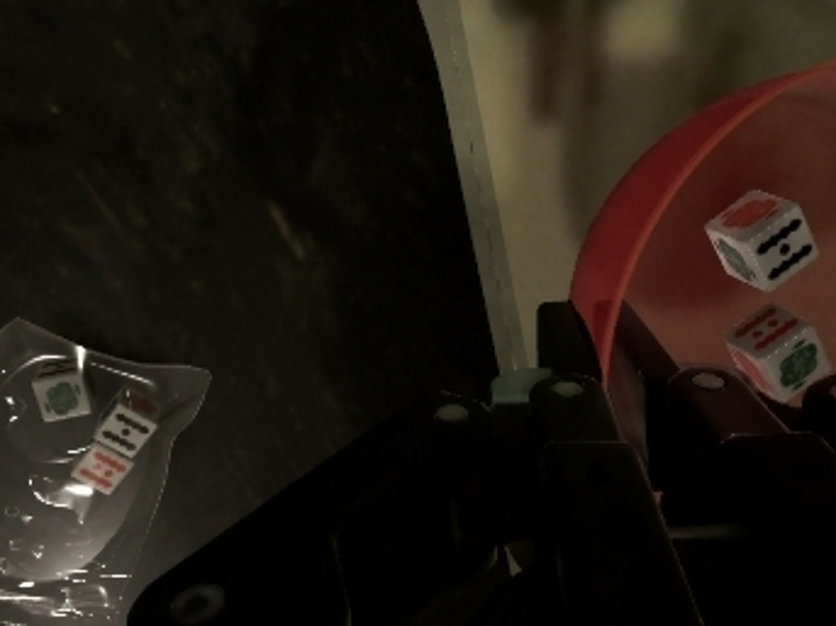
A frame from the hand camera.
1. Move the end effector until it points at the small white die at pixel (781,359) — how far in each direction, sideways and vertical, in inches?
Right 2.1 inches, then down 0.5 inches
2. Move the end effector until it points at the clear plastic bag at pixel (76,446) — how far in each direction, sideways and vertical, in inches?
Left 5.8 inches, then down 2.9 inches
3. Move the end effector until it points at the white die at pixel (749,239) — how far in each direction, sideways and vertical, in inches?
Right 1.6 inches, then up 0.7 inches
4. how far ahead along the gripper direction is the white die at pixel (749,239)
Give it in inches.
0.7 inches
5. Suppose you drive the end effector forward by 0.4 inches. Would you still come up short of the small white die at pixel (781,359)?
Yes
